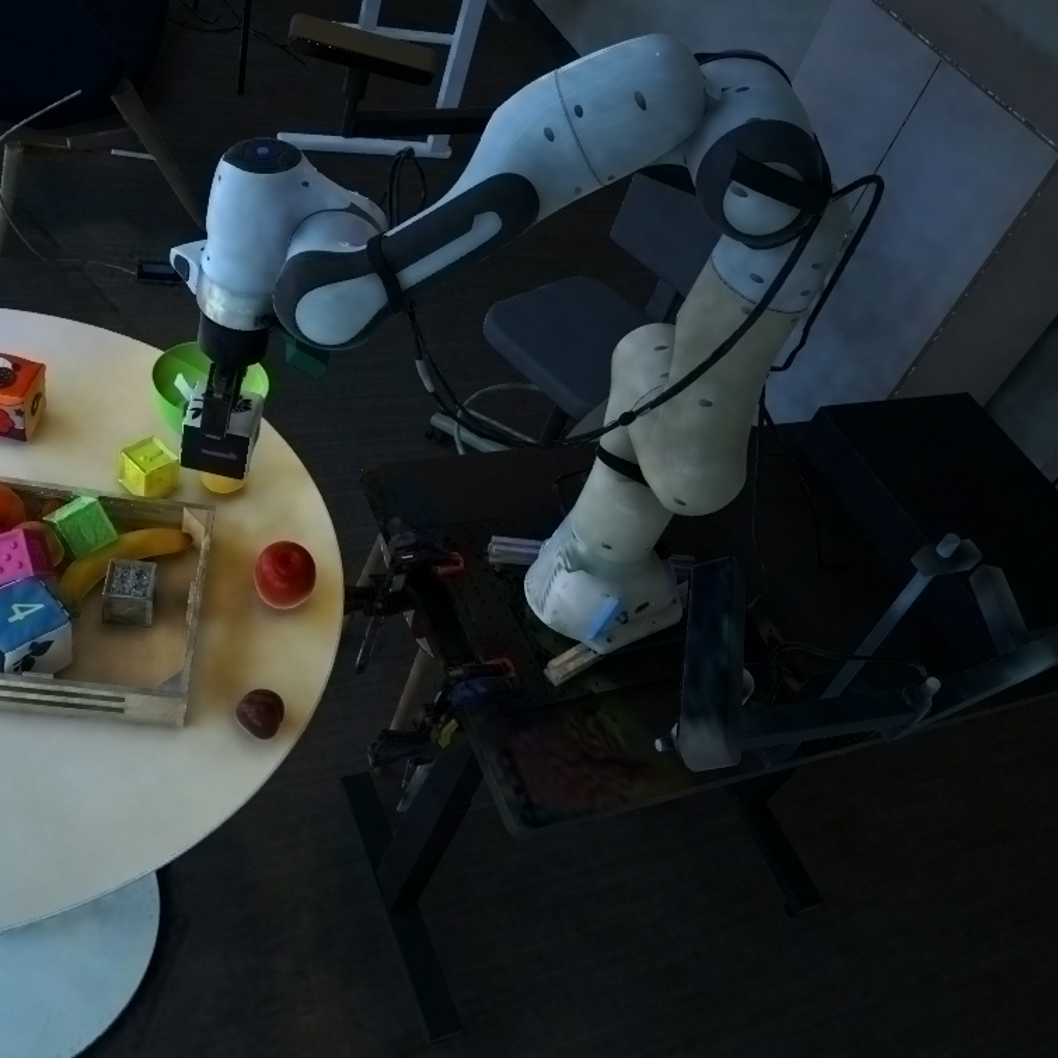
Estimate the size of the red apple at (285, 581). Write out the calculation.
Physical span ≈ 7.9 cm
Edges: (285, 541), (285, 608)
Span in the image = 608 − 541 = 67 px
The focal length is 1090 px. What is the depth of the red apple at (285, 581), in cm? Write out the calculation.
Depth = focal length × physical span ÷ span in the image = 1090 × 7.9 ÷ 67 = 128.5 cm
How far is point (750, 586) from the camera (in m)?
1.619
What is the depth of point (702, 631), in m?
0.761
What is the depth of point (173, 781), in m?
1.143
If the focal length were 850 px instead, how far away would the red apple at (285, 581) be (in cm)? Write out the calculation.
Depth = focal length × physical span ÷ span in the image = 850 × 7.9 ÷ 67 = 100.2 cm
